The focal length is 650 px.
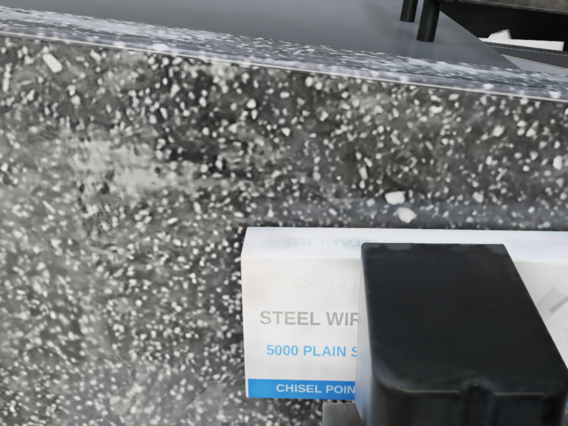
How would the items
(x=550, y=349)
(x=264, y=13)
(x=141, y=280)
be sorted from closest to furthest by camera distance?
(x=550, y=349), (x=141, y=280), (x=264, y=13)

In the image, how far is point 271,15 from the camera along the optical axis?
0.379 meters

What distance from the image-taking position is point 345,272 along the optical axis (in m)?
0.199

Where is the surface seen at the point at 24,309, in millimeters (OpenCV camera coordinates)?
(-94, 35, 236)

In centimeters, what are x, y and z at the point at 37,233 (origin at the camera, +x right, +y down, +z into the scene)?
(-8.4, 0.7, 22.3)

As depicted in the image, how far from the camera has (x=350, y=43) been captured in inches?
12.58

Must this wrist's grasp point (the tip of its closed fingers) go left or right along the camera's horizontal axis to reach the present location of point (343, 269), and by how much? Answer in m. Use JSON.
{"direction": "left", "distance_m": 0.020}

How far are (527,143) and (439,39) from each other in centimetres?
18.2

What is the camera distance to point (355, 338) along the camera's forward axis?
0.208 m

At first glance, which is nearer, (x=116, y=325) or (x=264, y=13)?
(x=116, y=325)

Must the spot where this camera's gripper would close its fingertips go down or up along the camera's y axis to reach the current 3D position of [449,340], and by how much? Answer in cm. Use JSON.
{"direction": "up", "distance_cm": 2.9}

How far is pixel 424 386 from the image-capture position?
124 millimetres

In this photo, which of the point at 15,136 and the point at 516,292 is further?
the point at 15,136

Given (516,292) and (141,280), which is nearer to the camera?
(516,292)

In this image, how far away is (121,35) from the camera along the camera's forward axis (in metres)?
0.202

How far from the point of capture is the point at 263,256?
198 millimetres

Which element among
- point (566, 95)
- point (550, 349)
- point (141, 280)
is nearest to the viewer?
point (550, 349)

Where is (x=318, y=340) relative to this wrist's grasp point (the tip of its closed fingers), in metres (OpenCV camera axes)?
(-0.027, -0.015, 0.047)

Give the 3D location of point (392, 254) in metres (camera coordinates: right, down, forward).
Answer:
(0.028, 0.011, 0.170)

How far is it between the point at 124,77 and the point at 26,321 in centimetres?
10.0

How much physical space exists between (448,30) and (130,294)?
0.274 meters

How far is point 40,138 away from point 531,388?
0.530 feet

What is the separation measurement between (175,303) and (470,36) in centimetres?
25.9

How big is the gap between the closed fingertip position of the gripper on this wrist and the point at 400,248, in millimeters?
48

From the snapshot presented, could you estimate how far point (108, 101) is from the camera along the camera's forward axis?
203 millimetres

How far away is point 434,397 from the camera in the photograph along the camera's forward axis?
124 millimetres

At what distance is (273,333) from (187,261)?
4.0cm
